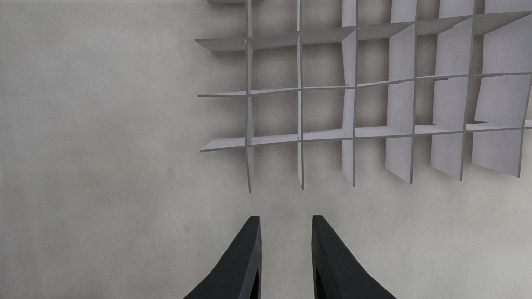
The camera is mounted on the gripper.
Prompt: Shift needed to aim at the grey cardboard divider grid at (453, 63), excluding any forward motion? Answer in millimetres.
Response: right: 63 mm, up: 36 mm

Prompt: Does the ray from the fingers go within 47 mm of the spot at (497, 139)? Answer yes or no.
Response: no

Prompt: What 3D move, in the hand's own frame, puts the fingertips on the spot at (400, 61)? Answer in millimetres.
Response: right: 44 mm, up: 36 mm, forward: 56 mm

Prompt: Report the horizontal and vertical correction that brings the gripper in line with the spot at (453, 5). Answer in millimetres.
Response: right: 63 mm, up: 55 mm

